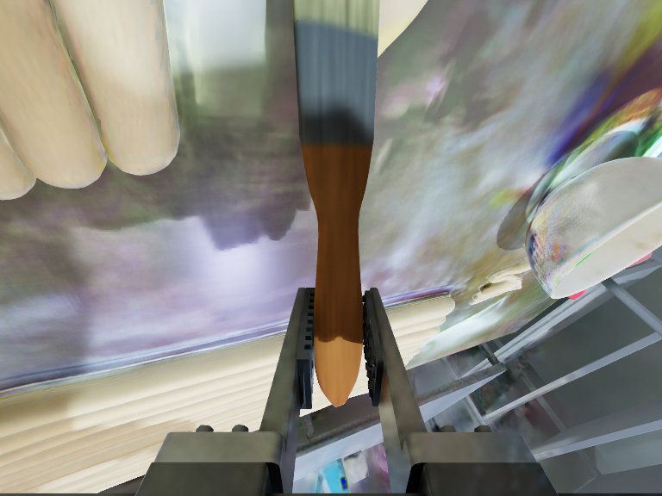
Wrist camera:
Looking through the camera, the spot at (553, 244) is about 25.8cm away.
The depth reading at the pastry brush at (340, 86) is 9.4cm.
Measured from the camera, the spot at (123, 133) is 10.1cm away.
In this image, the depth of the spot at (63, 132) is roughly 9.6cm.
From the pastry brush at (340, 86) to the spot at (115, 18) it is 6.4cm.
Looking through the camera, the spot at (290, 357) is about 9.1cm away.
